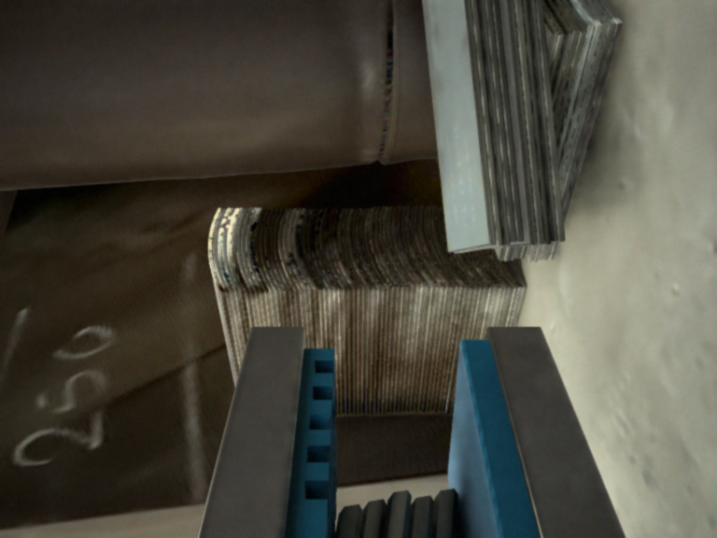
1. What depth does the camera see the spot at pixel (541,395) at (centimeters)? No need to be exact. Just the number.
7
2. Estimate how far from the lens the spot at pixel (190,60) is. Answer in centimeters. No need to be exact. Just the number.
33
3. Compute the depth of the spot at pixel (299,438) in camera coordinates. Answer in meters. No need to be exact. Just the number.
0.07
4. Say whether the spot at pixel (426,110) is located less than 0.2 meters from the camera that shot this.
No
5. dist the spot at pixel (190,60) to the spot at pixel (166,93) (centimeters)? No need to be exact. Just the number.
2
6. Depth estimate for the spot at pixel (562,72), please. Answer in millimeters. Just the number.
254
